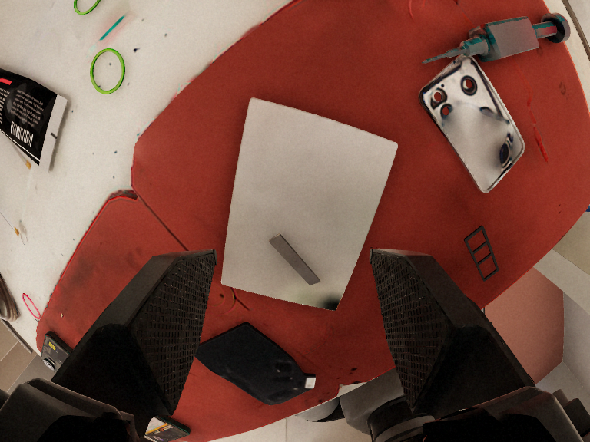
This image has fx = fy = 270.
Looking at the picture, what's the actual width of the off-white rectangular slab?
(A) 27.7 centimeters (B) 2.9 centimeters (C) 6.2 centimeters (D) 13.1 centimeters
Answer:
C
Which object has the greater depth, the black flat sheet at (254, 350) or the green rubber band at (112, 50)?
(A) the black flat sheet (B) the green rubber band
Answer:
A
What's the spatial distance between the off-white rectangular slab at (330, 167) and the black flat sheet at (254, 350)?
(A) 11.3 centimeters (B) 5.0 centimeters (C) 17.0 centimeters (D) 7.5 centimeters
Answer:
A
